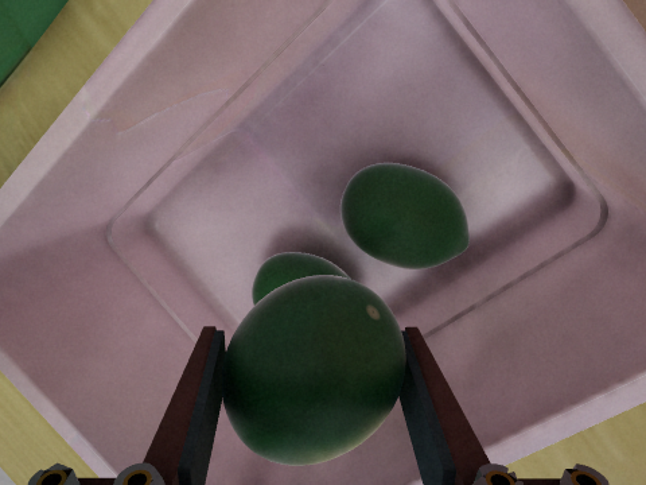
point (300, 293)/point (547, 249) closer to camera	point (300, 293)
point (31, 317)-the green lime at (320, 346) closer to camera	green lime at (320, 346)
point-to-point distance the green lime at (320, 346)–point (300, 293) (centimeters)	2
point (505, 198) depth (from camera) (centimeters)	30
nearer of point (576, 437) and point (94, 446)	point (94, 446)
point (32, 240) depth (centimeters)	24
